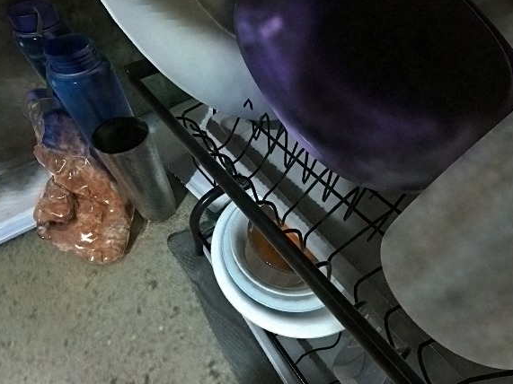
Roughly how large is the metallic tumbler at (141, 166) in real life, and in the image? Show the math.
Physical size ≈ 18.8 cm
Edges: (110, 122), (173, 211)
Apparent size = √((173 - 110)² + (211 - 122)²) = 109 px
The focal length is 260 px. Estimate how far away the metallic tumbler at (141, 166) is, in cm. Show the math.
Distance = focal length · physical size / apparent size = 260 · 18.8 / 109 = 44.8 cm
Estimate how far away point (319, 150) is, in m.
0.130
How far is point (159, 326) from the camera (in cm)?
39.3
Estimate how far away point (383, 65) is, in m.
0.146
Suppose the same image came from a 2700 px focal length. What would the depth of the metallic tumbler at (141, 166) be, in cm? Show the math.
Distance = focal length · physical size / apparent size = 2700 · 18.8 / 109 = 465.7 cm
